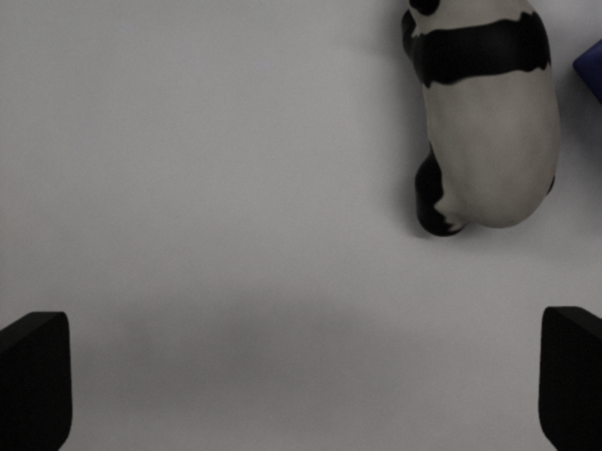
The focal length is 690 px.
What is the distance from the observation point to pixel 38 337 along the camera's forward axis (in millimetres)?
104

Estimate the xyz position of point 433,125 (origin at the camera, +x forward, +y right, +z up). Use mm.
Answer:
(191, 36, 27)

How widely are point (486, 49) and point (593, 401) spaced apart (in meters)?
0.10

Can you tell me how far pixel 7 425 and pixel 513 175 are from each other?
0.13 m

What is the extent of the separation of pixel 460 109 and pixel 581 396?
0.10 m

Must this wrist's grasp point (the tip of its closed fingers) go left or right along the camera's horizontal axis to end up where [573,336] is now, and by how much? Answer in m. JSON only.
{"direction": "right", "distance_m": 0.040}

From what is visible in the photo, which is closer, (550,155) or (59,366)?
(59,366)

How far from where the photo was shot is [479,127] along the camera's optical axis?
0.585ft

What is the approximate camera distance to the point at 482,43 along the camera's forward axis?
6.83 inches

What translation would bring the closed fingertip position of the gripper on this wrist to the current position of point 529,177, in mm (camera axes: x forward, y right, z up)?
(52, 59, 36)

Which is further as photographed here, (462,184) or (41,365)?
(462,184)

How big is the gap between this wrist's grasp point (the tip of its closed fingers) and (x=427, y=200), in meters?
0.08

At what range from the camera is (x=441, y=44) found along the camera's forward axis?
0.18 meters

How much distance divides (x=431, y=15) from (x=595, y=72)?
0.186 ft

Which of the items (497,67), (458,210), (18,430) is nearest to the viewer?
(18,430)

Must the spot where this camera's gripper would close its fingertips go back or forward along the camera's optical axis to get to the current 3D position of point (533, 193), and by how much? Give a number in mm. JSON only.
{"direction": "forward", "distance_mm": 55}

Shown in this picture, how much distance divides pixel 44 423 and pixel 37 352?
0.01 m

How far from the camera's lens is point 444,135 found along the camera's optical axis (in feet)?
0.61

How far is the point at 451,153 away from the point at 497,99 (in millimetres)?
19

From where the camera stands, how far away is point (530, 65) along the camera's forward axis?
0.18 meters

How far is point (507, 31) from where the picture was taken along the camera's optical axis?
0.568ft

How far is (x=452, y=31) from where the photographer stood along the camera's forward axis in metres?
0.18

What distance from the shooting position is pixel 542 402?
117mm

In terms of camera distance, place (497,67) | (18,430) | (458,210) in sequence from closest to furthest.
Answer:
(18,430)
(497,67)
(458,210)

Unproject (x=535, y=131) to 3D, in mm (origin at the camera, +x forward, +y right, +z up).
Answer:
(178, 60, 24)

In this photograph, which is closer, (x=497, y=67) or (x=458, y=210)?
(x=497, y=67)

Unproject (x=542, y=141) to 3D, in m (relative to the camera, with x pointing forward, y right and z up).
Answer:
(0.179, 0.062, 0.022)
